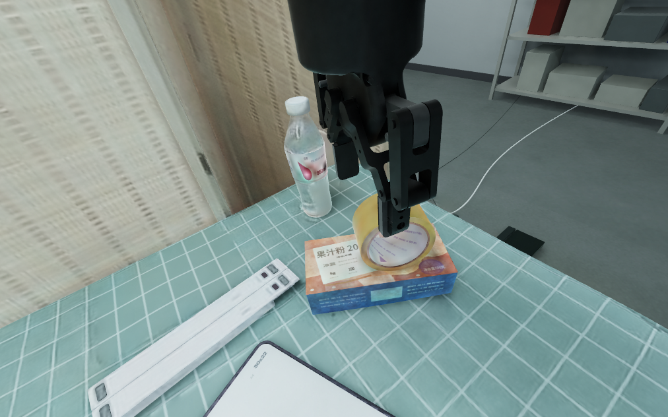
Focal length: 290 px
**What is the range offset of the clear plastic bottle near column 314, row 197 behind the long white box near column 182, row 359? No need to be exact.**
17 centimeters.

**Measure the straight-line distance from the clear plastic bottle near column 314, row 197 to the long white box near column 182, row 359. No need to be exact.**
30 centimeters.

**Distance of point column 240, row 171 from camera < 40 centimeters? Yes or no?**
No.

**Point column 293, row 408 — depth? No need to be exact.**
31 centimeters.

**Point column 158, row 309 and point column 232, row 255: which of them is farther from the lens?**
Point column 232, row 255.

